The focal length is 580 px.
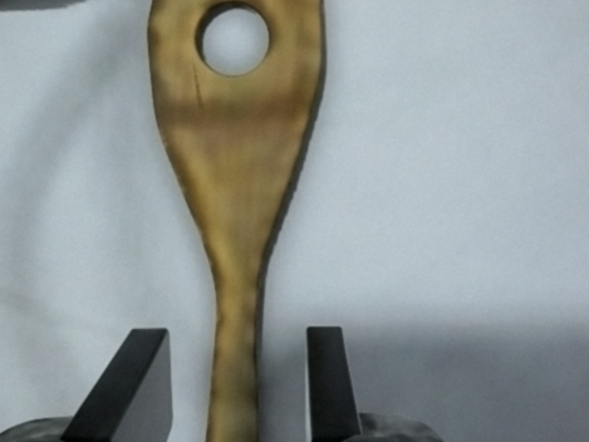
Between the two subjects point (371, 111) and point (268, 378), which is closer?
point (371, 111)

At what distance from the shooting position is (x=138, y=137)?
20.2 centimetres

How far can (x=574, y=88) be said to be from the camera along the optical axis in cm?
19.5

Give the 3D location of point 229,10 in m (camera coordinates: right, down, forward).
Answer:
(-0.022, -0.071, 0.192)

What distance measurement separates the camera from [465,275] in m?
0.21

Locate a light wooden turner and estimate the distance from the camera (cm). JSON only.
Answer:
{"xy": [236, 134], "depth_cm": 19.4}

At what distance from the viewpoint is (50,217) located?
209 millimetres

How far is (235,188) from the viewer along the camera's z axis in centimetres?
19.7

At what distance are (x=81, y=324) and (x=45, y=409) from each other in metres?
0.04

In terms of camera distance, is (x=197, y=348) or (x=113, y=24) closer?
(x=113, y=24)

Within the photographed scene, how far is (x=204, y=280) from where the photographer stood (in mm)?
212

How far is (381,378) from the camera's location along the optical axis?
0.714ft

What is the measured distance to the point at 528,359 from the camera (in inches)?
8.45

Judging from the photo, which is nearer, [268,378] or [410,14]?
[410,14]

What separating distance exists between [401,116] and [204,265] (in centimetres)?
8.7

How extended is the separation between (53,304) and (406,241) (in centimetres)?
12.9

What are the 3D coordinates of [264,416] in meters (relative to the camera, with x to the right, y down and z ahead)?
(-0.011, 0.071, 0.222)

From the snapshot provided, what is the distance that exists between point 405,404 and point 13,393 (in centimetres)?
14.4
